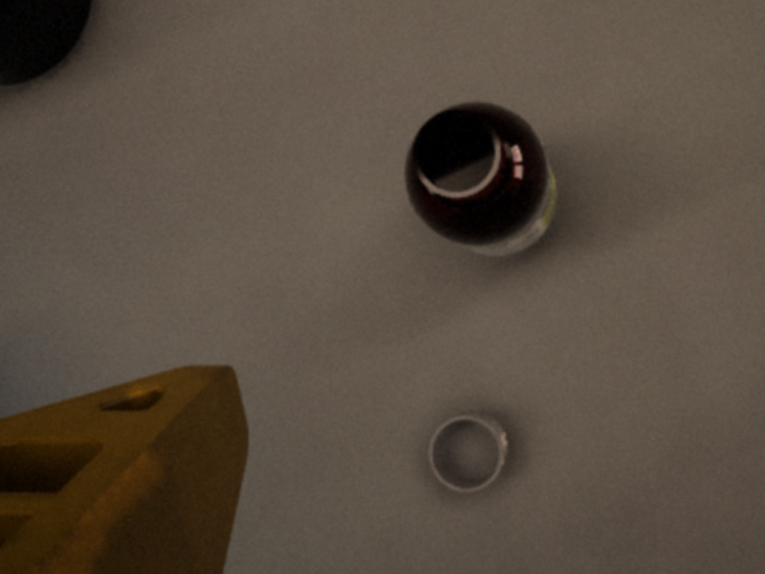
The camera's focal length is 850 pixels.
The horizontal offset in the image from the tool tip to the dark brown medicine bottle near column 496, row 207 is 4 millimeters left.
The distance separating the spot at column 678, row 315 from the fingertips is 252 millimeters.
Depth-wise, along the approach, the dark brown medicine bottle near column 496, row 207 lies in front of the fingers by 149 millimeters.
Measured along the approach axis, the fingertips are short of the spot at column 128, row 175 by 255 millimeters.
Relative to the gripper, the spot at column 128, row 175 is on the left.
